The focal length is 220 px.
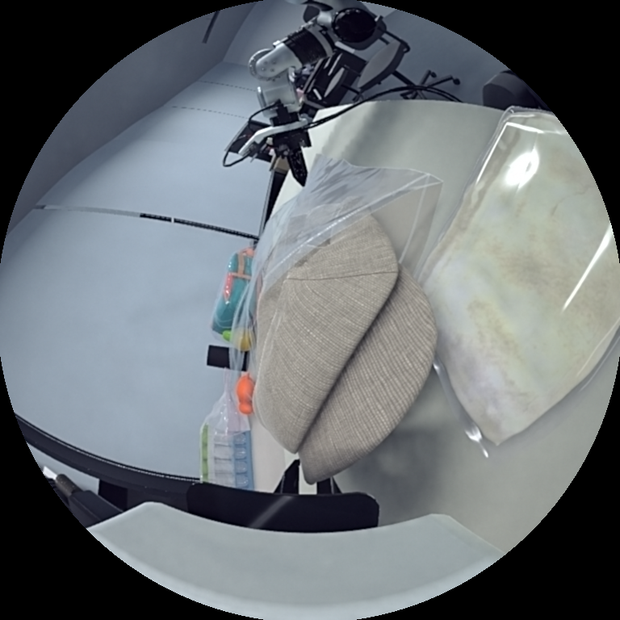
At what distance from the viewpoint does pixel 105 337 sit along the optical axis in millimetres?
639

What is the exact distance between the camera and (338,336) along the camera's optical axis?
0.274 ft

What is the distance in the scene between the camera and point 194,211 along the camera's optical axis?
52.71 inches

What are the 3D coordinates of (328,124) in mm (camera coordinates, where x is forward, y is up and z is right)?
(350, 406, 40)

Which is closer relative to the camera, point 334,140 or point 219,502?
point 219,502

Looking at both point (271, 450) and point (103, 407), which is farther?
point (103, 407)

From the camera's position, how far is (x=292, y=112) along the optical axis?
0.228m

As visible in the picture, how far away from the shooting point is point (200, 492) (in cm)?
2.8

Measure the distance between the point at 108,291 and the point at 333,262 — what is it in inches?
47.87

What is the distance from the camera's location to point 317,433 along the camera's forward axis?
0.080 meters

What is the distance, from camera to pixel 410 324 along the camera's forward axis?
7.8cm

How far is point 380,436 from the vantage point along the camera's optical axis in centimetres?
6.2

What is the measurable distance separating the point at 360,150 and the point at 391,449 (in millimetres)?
295

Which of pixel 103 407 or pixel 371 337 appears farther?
pixel 103 407

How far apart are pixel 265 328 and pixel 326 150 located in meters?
0.334

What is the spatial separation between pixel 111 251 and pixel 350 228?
1456 millimetres

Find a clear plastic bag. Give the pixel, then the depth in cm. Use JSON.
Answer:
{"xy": [409, 190], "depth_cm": 8.4}

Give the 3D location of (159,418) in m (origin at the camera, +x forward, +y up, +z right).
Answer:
(0.599, -0.407, -0.564)
